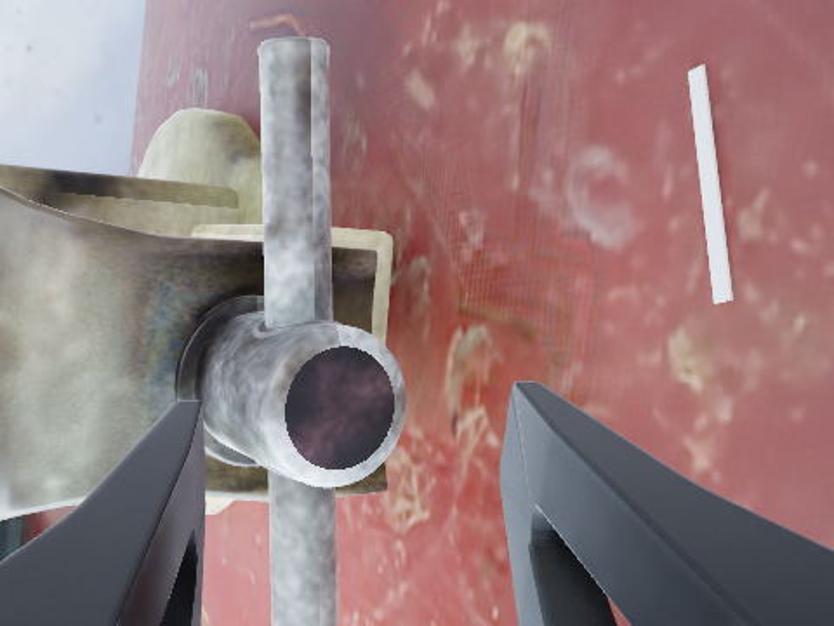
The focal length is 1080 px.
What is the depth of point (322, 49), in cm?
19.1
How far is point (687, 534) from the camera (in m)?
0.08
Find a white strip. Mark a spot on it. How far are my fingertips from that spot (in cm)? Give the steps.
Where the fingertips would meet: pixel (353, 438), depth ≈ 12.2 cm
White strip: pixel (701, 98), depth ≈ 18.6 cm
Forward = object depth - fingertip depth = 18.6 - 12.2 = 6.4 cm
Right of the fingertips ≈ 6.5 cm
Down from the fingertips ≈ -5.1 cm
Distance = sqrt(forward^2 + right^2 + down^2) = sqrt(6.4^2 + 6.5^2 + (-5.1)^2) = 10.5 cm
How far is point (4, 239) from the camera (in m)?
0.20
